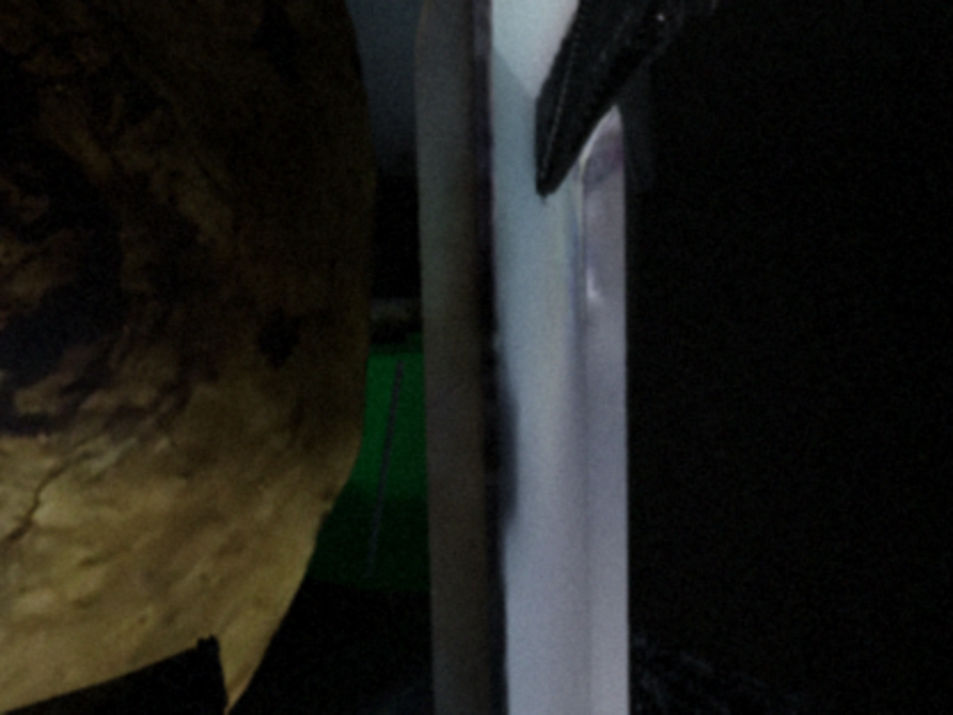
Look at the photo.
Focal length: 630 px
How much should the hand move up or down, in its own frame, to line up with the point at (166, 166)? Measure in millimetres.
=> Shift 148 millimetres up.
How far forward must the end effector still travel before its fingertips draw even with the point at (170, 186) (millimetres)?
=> Still 226 millimetres.
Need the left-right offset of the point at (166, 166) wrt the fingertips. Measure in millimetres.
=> Should be 142 millimetres left.
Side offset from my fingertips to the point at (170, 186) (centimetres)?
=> About 14.1 centimetres left, I think.
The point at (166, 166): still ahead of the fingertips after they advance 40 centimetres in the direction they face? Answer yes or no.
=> no
